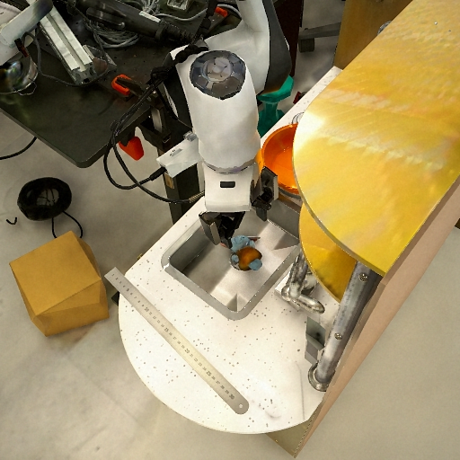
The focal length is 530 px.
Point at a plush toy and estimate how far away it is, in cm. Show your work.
Pixel: (249, 262)
Edges: (244, 236), (247, 270)
Size in pixels = √((247 - 244)² + (270 - 236)²) = 34 px
True size ≈ 6.3 cm
Distance = focal length · true size / size in pixels = 530 · 6.3 / 34 = 98.2 cm
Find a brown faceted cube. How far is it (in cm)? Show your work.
Pixel: (53, 284)
Edges: (45, 243), (78, 327)
Size in pixels = √((78 - 45)² + (327 - 243)²) = 90 px
True size ≈ 24.5 cm
Distance = focal length · true size / size in pixels = 530 · 24.5 / 90 = 144.3 cm
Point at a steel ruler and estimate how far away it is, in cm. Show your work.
Pixel: (212, 381)
Edges: (108, 271), (246, 411)
Size in pixels = √((246 - 108)² + (411 - 271)²) = 197 px
True size ≈ 32.9 cm
Distance = focal length · true size / size in pixels = 530 · 32.9 / 197 = 88.5 cm
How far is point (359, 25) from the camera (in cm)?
105.9
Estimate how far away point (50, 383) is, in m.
1.392
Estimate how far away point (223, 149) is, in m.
0.691
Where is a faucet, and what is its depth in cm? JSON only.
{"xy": [300, 272], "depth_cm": 71.6}
